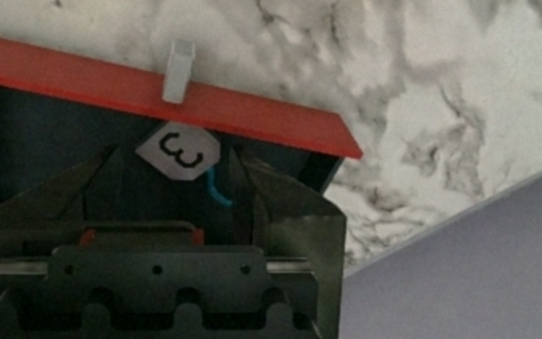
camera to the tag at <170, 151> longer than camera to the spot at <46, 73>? Yes
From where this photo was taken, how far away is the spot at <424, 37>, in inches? 7.3 in
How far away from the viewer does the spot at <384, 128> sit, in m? 0.217 m
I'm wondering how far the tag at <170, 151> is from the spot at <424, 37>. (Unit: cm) 12.9 cm
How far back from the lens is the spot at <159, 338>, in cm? 8.7 cm
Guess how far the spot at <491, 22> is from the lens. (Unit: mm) 188 mm
